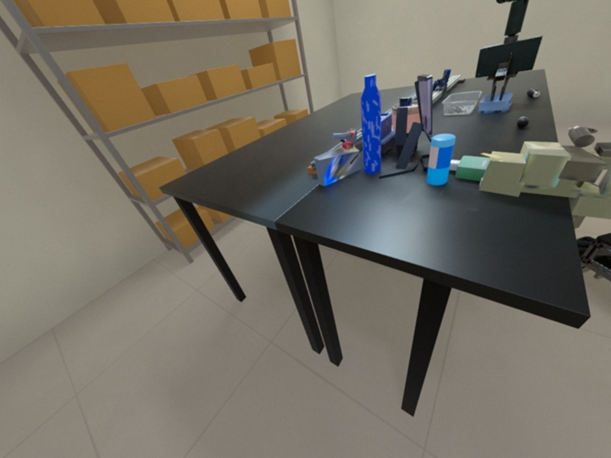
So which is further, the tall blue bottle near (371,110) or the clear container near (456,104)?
the clear container
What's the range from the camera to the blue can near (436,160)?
roughly 17.8 inches
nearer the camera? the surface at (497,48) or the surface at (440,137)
the surface at (440,137)
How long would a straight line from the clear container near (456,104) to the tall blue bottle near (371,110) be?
roughly 21.2 inches
